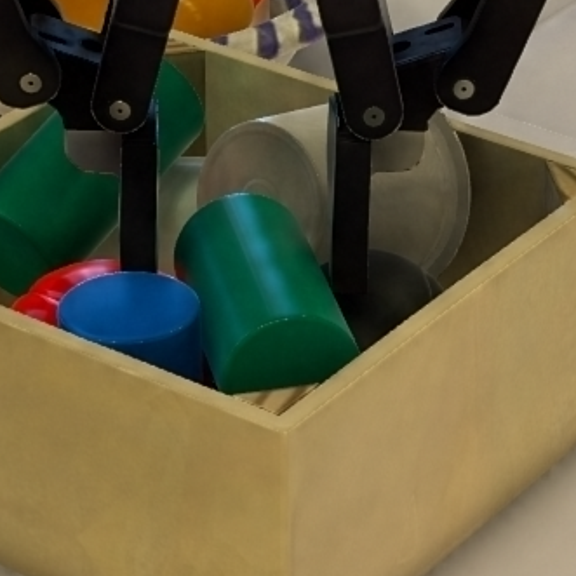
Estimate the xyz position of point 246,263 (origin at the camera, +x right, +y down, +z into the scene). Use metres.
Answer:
(-0.009, -0.005, 0.634)

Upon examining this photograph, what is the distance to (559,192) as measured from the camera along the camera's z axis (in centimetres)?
67.8

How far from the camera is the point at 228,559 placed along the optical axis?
24.28 inches

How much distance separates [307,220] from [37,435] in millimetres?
81

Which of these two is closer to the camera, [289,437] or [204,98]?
[289,437]

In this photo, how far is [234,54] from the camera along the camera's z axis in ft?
2.419

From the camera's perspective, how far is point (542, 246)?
2.165ft

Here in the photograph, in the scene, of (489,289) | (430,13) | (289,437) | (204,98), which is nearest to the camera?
(289,437)

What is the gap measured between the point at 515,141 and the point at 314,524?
0.126 meters

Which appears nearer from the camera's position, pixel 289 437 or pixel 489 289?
pixel 289 437

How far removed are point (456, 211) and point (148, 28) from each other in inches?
4.47

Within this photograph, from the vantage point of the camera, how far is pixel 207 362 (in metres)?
0.661

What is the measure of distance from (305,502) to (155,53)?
96 mm

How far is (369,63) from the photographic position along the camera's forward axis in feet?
2.046

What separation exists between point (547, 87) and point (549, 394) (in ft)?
0.609

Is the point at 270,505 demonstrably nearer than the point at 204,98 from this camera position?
Yes

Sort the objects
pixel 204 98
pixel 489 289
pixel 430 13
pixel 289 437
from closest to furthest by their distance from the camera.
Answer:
pixel 289 437, pixel 489 289, pixel 204 98, pixel 430 13

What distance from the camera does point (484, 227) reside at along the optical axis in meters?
0.710

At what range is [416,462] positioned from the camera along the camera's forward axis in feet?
2.104

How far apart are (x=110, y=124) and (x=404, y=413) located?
8.4cm

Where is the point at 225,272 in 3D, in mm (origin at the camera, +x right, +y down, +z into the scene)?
(-13, -3, 636)

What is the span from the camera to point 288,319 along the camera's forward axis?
0.612 metres

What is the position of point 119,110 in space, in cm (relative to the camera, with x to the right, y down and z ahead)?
(-3.4, -3.6, 62.8)
